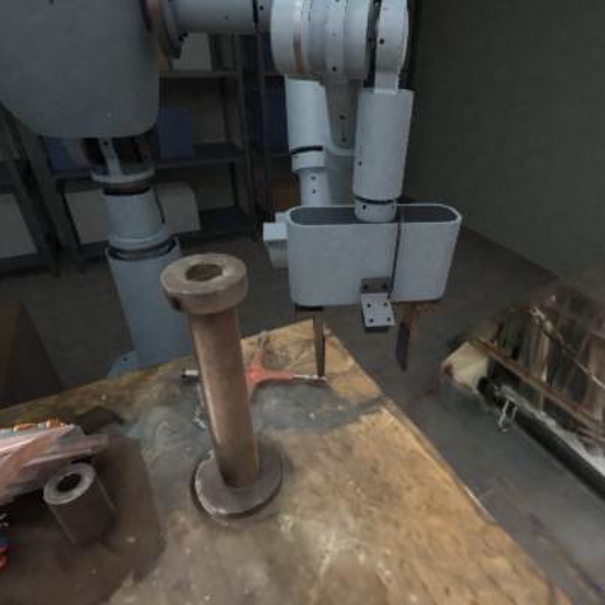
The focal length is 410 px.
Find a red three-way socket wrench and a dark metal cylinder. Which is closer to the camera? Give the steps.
Red three-way socket wrench: pixel (251, 372), depth ≈ 58.0 cm
Dark metal cylinder: pixel (89, 521), depth ≈ 38.0 cm
Compare the depths: 38.0 < 58.0
Closer: dark metal cylinder
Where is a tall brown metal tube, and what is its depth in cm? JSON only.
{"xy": [251, 480], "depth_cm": 44.1}
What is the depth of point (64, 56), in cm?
59.2
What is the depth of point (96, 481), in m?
0.38
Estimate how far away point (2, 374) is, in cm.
115.3
